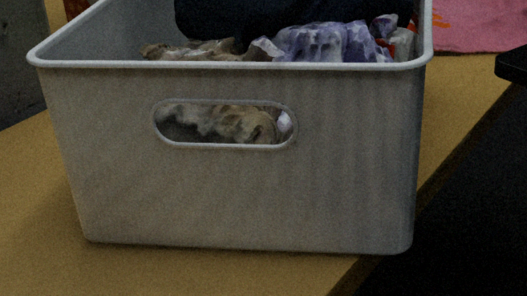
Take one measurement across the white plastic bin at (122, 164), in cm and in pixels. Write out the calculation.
Actual size: about 27.2 cm
Edge pixels: (45, 102), (423, 102)
Size in pixels = 423 - 45 = 378 px
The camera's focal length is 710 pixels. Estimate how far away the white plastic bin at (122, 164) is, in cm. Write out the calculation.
Distance from the camera = focal length * actual size / size in pixels = 710 * 27.2 / 378 = 51.1 cm
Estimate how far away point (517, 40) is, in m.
0.94
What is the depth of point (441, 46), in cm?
91.8
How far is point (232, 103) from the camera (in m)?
0.50
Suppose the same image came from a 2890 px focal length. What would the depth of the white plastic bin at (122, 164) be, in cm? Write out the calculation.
Distance from the camera = focal length * actual size / size in pixels = 2890 * 27.2 / 378 = 208.0 cm
